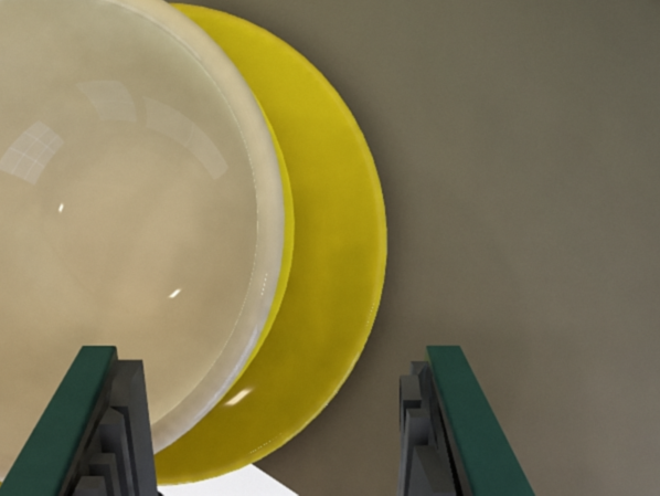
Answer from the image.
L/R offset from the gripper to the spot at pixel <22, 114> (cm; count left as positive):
6.3
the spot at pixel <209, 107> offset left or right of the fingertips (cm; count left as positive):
1.6
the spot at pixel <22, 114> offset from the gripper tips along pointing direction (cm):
9.2
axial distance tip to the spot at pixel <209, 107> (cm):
8.5
